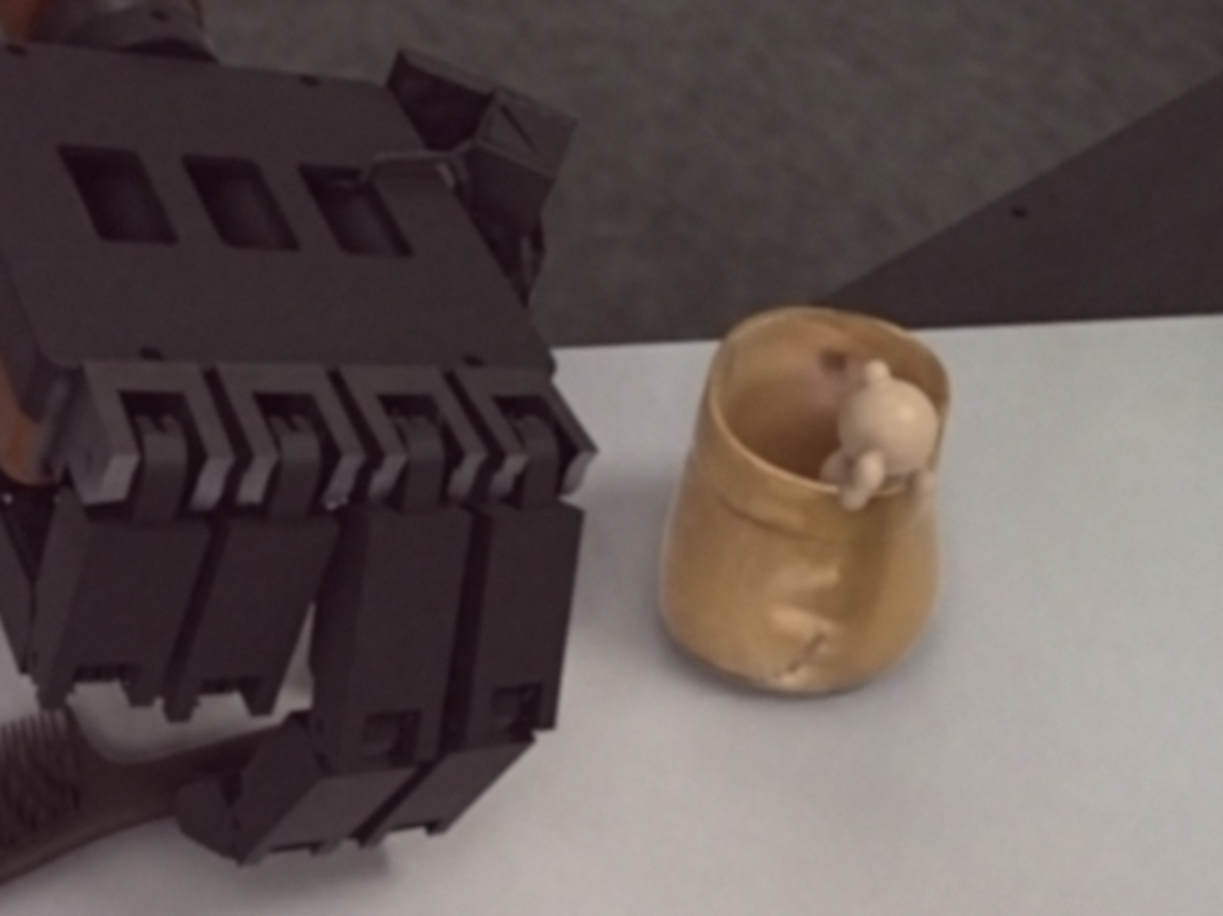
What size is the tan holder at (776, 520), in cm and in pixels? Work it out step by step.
Real size ≈ 10.9 cm
Edge pixels: (795, 690), (814, 308)
Size in the image = √((814 − 795)² + (690 − 308)²) = 382 px
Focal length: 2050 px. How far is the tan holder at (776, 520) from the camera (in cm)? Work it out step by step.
Depth = focal length × real size ÷ size in the image = 2050 × 10.9 ÷ 382 = 58.5 cm
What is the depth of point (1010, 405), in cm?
67.5
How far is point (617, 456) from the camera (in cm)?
64.2
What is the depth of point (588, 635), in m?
0.589
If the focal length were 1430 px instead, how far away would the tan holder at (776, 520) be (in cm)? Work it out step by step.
Depth = focal length × real size ÷ size in the image = 1430 × 10.9 ÷ 382 = 40.8 cm
